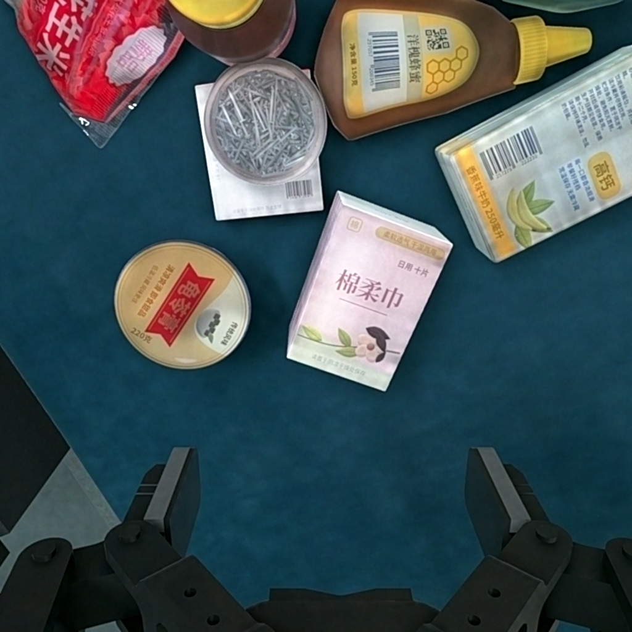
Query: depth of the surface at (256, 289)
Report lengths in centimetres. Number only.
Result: 38.5
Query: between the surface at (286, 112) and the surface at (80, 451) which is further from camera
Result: surface at (80, 451)
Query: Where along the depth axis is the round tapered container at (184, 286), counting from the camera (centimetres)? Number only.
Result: 33.2
